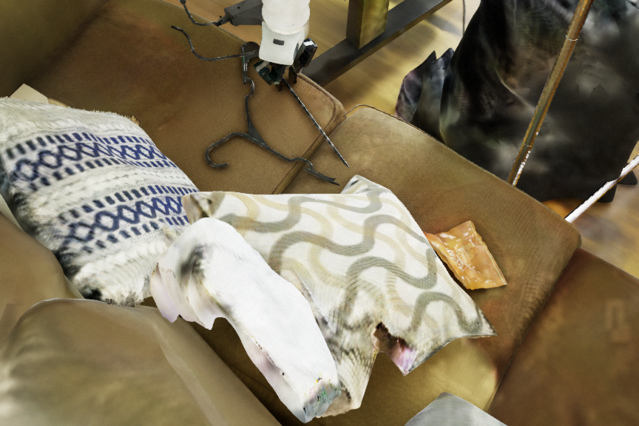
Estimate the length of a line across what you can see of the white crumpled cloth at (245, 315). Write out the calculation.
True size ≈ 32.6 cm
Opposite edges: (170, 246), (335, 397)
Apparent size = √((335 − 170)² + (397 − 246)²) = 224 px
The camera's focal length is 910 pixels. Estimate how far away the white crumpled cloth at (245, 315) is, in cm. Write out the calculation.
Depth = focal length × true size / apparent size = 910 × 32.6 / 224 = 132.4 cm
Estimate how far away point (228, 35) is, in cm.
192.3
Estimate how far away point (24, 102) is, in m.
1.491
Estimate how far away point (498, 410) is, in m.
1.593
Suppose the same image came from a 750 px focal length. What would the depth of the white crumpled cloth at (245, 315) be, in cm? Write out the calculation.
Depth = focal length × true size / apparent size = 750 × 32.6 / 224 = 109.2 cm
